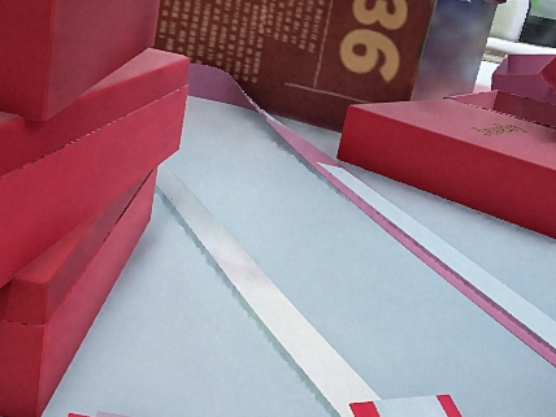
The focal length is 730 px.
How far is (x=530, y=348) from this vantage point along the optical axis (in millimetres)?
159

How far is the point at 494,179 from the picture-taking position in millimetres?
249

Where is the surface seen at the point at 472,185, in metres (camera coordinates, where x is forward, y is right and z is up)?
(0.254, 0.067, 0.008)

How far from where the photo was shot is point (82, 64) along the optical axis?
0.107 m

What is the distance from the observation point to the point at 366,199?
0.782 feet

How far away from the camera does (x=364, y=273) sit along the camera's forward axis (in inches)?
7.17

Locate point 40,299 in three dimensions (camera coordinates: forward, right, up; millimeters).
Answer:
(98, -32, -12)

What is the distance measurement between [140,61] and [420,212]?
0.406 ft

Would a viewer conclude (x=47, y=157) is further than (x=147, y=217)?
No

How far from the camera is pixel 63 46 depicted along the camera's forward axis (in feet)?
0.312

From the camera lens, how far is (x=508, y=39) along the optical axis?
1093 millimetres

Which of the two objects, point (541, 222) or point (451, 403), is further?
point (541, 222)

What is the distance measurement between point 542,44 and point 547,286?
1042mm

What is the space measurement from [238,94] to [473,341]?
0.211 metres

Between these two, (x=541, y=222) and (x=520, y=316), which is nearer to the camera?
(x=520, y=316)

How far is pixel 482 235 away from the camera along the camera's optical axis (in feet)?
0.756

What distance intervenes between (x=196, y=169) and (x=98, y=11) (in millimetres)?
129

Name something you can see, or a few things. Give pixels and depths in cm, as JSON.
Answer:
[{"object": "red box lid", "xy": [439, 142], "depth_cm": 25.9}, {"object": "long white strip", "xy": [283, 315], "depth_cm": 14.8}]
